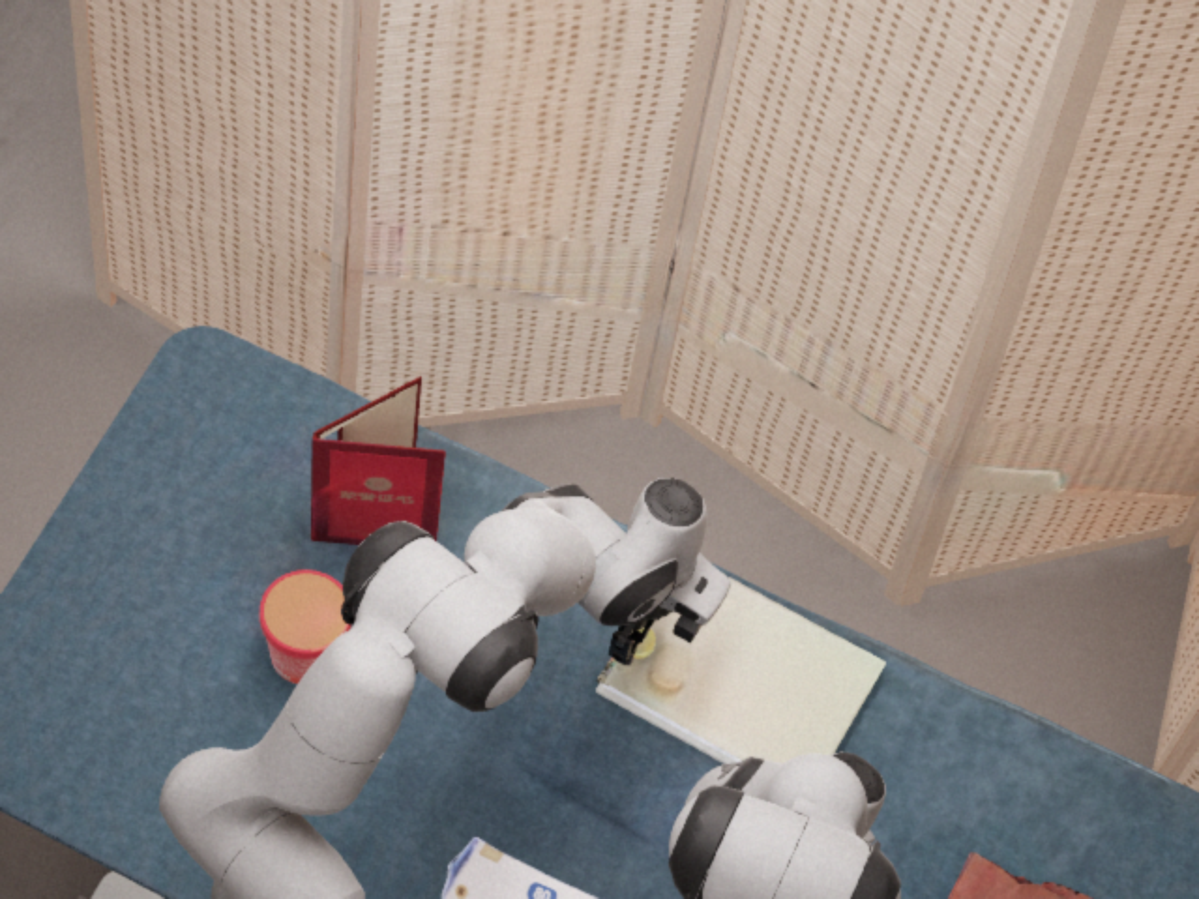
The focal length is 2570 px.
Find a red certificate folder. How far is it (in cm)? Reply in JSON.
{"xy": [375, 433], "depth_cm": 313.8}
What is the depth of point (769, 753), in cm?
314.1
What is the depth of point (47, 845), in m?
3.79
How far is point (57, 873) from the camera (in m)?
3.77
